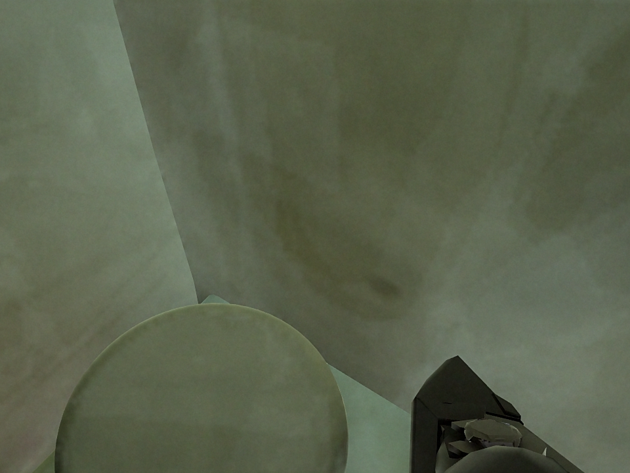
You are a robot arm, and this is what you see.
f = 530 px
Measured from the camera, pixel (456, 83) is 0.087m away.
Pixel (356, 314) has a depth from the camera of 0.150m.
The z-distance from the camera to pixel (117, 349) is 0.099m.
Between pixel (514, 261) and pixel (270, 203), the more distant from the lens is pixel (270, 203).
